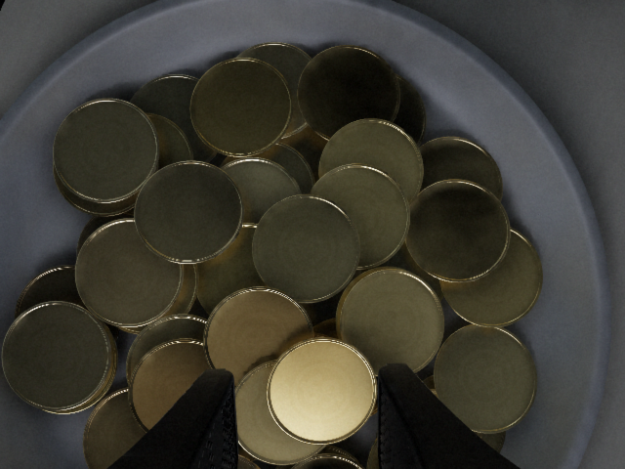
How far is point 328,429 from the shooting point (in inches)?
6.74

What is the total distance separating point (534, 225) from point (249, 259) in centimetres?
9.3

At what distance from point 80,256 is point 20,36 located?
8.1cm

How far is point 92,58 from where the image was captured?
174 millimetres

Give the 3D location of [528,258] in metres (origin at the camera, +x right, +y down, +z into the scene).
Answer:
(0.070, 0.008, 0.182)

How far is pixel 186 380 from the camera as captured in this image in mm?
172

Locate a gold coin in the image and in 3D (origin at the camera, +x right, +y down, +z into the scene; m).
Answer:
(338, 393), at (0.008, 0.048, 0.170)

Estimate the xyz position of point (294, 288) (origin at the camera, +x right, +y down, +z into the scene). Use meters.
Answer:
(-0.006, 0.017, 0.173)

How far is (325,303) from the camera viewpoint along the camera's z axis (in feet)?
0.588

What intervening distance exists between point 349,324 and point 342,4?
100 millimetres

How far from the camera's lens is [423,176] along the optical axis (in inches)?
7.28

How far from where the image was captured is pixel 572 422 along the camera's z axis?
167 millimetres

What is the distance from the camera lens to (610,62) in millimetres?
195

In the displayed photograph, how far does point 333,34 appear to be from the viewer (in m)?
0.185

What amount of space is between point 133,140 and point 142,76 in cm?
2.3
